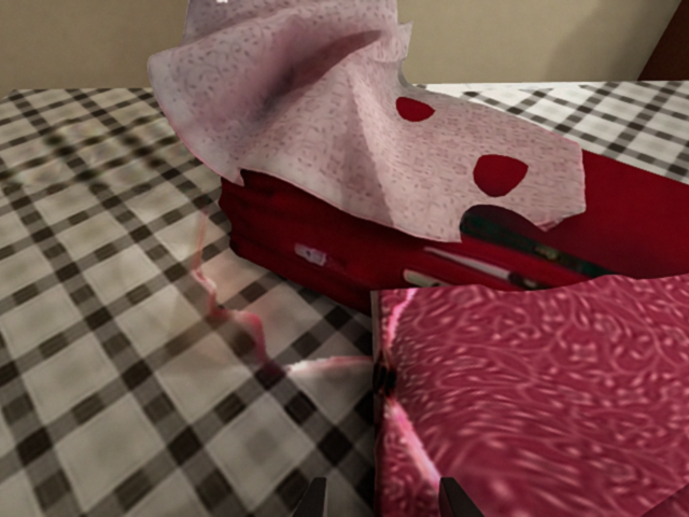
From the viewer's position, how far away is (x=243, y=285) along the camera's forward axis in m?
0.199

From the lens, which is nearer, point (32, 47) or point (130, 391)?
point (130, 391)

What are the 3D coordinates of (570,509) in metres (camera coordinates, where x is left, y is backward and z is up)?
(-0.072, -0.116, -0.080)

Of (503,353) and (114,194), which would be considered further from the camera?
(114,194)

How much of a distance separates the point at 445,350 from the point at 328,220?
0.083 m

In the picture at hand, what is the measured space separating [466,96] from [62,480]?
367mm

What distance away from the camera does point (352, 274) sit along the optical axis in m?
0.180

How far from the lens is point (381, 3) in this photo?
0.634 feet

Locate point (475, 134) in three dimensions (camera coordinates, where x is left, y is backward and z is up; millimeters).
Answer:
(-74, -207, 70)

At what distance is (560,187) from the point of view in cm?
17.3

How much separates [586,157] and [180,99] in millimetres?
209

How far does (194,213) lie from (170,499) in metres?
0.157

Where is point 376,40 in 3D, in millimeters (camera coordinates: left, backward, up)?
(-18, -202, 119)

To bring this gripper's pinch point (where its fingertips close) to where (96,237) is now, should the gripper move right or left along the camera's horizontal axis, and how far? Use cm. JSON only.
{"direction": "left", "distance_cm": 16.0}

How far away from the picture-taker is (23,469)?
0.474 feet

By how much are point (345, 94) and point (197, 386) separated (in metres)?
0.153

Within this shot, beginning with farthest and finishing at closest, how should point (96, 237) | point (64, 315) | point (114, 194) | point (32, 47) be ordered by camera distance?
point (32, 47) → point (114, 194) → point (96, 237) → point (64, 315)

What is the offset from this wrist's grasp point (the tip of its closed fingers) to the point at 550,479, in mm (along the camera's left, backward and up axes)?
(-56, -4, 0)

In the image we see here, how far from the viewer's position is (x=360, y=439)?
147mm

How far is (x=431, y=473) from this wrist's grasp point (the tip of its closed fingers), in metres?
0.019

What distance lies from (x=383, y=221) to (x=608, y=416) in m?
0.110

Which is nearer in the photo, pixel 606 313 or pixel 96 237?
pixel 606 313

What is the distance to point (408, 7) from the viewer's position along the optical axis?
4.760ft

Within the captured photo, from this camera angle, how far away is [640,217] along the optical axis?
0.531 ft

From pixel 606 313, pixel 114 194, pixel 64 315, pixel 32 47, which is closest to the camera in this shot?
pixel 606 313

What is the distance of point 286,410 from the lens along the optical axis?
155mm
